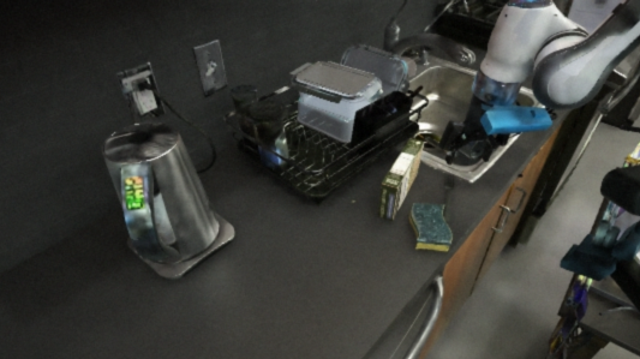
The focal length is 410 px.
Query: Which is more close to camera, the tap spout or the steel kettle near 163,161?
Result: the steel kettle
Query: how long is the steel kettle near 163,161 actually, not in the image
Answer in mm.
Result: 250 mm
